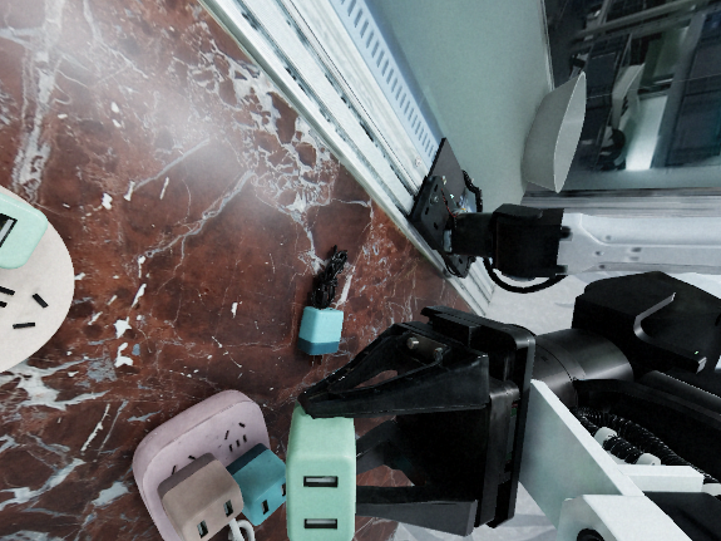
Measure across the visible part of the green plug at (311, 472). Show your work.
Actual size: about 2.5 cm
Edge pixels: (285, 472), (355, 472)
Apparent size = 355 - 285 = 70 px
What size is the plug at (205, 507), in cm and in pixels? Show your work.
Actual size: about 4.9 cm
Edge pixels: (180, 469), (220, 529)
Apparent size = sqrt((220 - 180)^2 + (529 - 469)^2) = 72 px
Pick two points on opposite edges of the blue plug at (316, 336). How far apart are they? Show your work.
Actual size: about 4.3 cm
Edge pixels: (299, 333), (339, 340)
Apparent size = sqrt((339 - 299)^2 + (340 - 333)^2) = 41 px
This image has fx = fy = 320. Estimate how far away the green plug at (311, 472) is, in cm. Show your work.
Depth = focal length * actual size / apparent size = 320 * 2.5 / 70 = 11.4 cm
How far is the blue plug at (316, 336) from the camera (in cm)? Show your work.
Depth = focal length * actual size / apparent size = 320 * 4.3 / 41 = 33.6 cm
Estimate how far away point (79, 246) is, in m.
0.193
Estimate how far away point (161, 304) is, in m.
0.232
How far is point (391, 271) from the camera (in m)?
0.436
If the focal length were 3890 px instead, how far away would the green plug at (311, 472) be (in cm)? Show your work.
Depth = focal length * actual size / apparent size = 3890 * 2.5 / 70 = 138.9 cm
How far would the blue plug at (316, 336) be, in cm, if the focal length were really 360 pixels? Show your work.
Depth = focal length * actual size / apparent size = 360 * 4.3 / 41 = 37.8 cm
